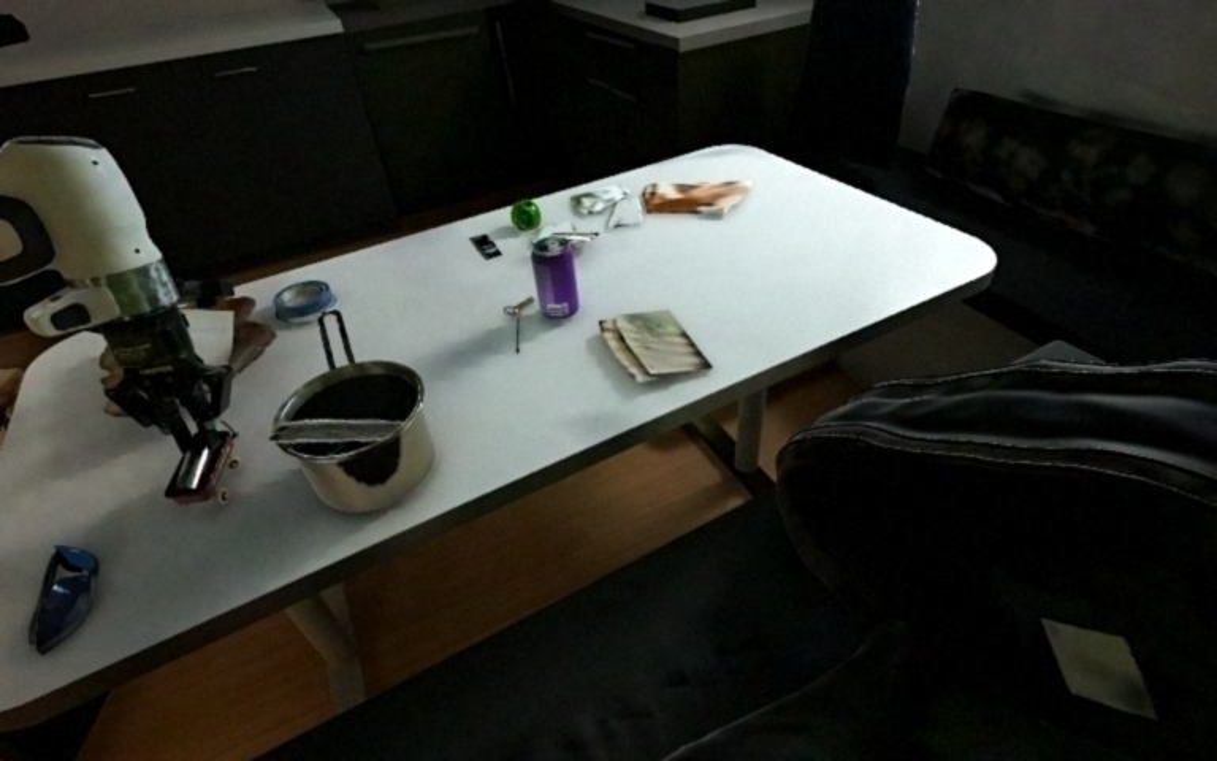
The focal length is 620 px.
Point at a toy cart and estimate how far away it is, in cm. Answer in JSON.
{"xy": [224, 460], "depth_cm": 76.6}
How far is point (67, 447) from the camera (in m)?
0.86
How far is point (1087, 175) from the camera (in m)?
1.39
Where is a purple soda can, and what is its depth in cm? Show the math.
Location: (549, 260)
Opposite edges: (549, 236), (561, 320)
Span in pixels = sqrt((561 - 549)^2 + (320 - 236)^2) = 85 px
Real span: about 13.2 cm
Depth = focal length * real span / span in pixels = 620 * 13.2 / 85 = 96.3 cm
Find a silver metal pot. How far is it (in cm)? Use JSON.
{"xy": [376, 487], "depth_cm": 70.6}
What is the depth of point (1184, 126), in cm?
136.3
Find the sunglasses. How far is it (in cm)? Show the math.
Location: (64, 617)
Opposite edges: (50, 651), (80, 550)
Span in pixels = sqrt((80 - 50)^2 + (651 - 550)^2) = 105 px
Real span: about 10.9 cm
Depth = focal length * real span / span in pixels = 620 * 10.9 / 105 = 64.4 cm
